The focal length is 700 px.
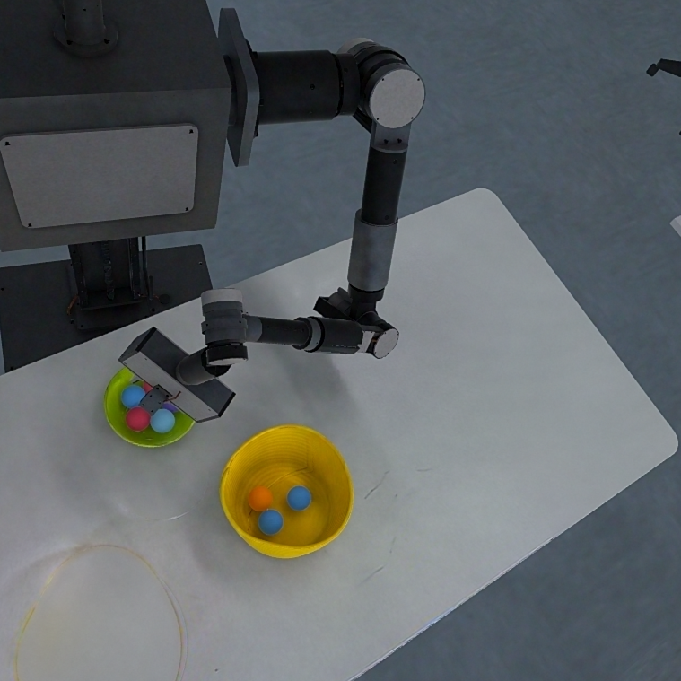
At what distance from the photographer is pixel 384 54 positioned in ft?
3.168

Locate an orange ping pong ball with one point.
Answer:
[264, 499]

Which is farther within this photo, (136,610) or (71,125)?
(136,610)

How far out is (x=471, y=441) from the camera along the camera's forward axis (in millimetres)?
1303

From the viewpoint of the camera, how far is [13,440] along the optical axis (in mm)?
1120

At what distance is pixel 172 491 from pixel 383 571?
14.61 inches

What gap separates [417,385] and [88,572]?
65.0 centimetres

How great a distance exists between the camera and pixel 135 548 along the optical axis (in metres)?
1.090

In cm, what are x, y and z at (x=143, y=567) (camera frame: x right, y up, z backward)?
(-30.4, -35.0, -108.1)

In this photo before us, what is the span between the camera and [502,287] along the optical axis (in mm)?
1481

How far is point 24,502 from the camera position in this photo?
108.4cm

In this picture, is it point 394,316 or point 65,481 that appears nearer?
point 65,481

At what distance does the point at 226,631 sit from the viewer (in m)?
1.067

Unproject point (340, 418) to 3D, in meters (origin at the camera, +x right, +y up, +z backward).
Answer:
(0.000, -0.141, -1.265)

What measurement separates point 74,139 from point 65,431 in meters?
0.529

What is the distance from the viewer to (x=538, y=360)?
1.419 metres

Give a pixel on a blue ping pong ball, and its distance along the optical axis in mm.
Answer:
[268,521], 1107 mm

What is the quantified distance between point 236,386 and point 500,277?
618 mm

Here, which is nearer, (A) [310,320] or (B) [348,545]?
(A) [310,320]
